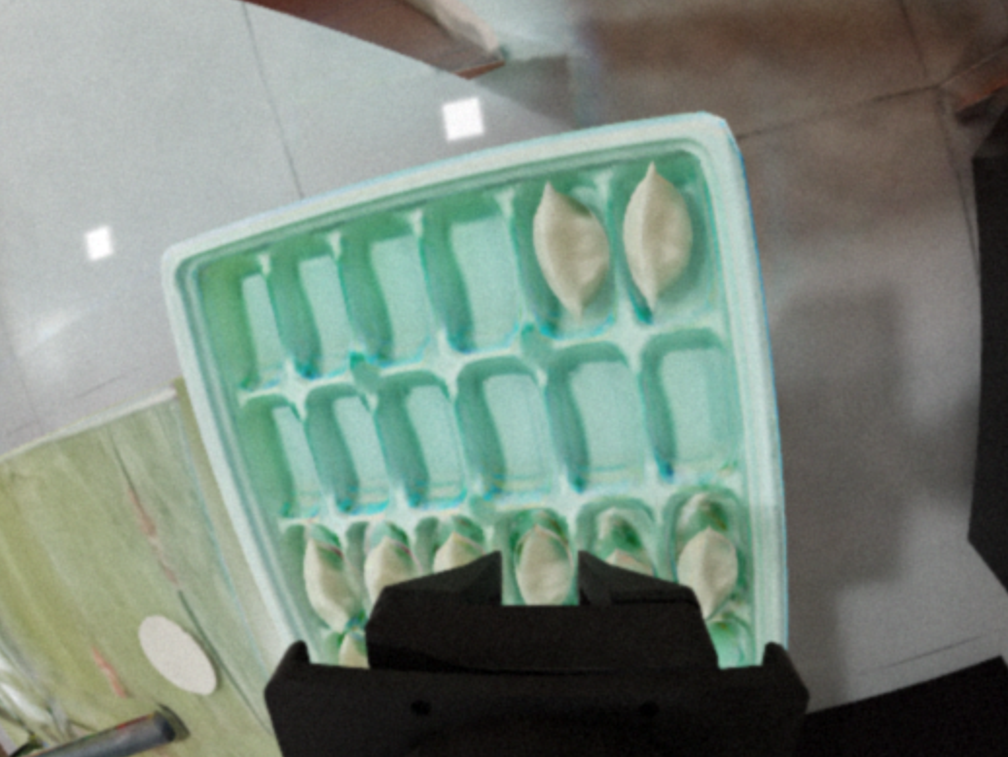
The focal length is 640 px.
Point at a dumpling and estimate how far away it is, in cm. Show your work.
Pixel: (658, 252)
Edge pixels: (624, 242), (690, 231)
Apparent span = √((690 - 624)² + (242 - 231)²) = 67 px
True span ≈ 2.3 cm
Depth = focal length × true span / apparent span = 640 × 2.3 / 67 = 22.0 cm
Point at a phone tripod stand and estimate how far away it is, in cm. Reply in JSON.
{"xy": [106, 744], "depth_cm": 35.2}
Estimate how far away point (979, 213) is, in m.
0.588
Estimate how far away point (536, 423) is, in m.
0.256
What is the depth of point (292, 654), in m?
0.108
